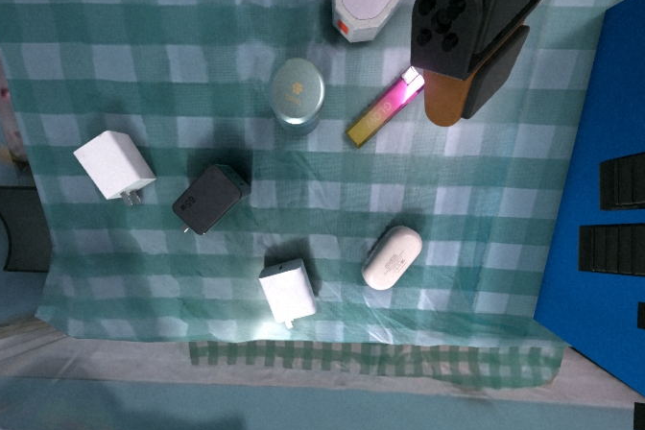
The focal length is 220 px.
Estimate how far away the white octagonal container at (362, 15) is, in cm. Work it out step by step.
Real size ~ 6.2 cm
Edge pixels: (332, 0), (404, 0)
Size in pixels = 404 - 332 = 72 px
Distance = focal length * real size / size in pixels = 220 * 6.2 / 72 = 18.9 cm
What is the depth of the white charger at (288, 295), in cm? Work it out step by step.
Real size ~ 6.5 cm
Edge pixels: (278, 263), (296, 317)
Size in pixels = sqrt((296 - 278)**2 + (317 - 263)**2) = 57 px
Distance = focal length * real size / size in pixels = 220 * 6.5 / 57 = 25.1 cm
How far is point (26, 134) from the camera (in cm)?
23.6
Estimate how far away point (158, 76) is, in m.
0.218
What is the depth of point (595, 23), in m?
0.193
